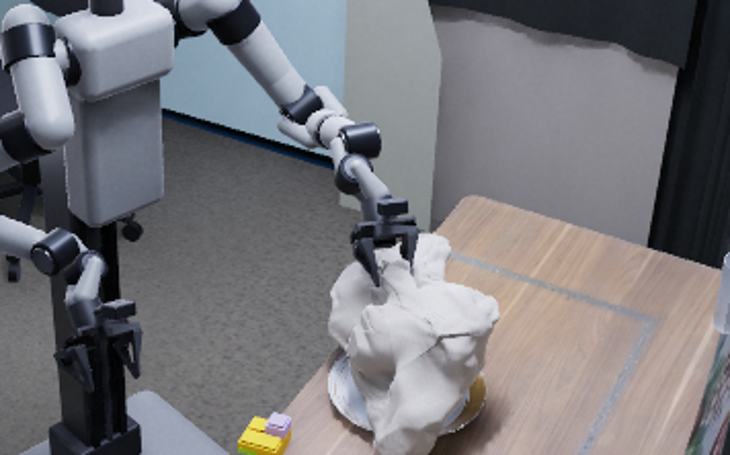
Can you estimate how far the beige jacket @ (409, 331) is from the point at (60, 197)?
=> 0.87 m
So is the beige jacket @ (409, 331) further from the camera than 1 m, would you say?
=> yes
Report the point-to-point distance between the point at (351, 347) and the point at (480, 300).
=> 0.22 m
What's the distance to the point at (480, 300) from the camera position?
=> 2.40 m
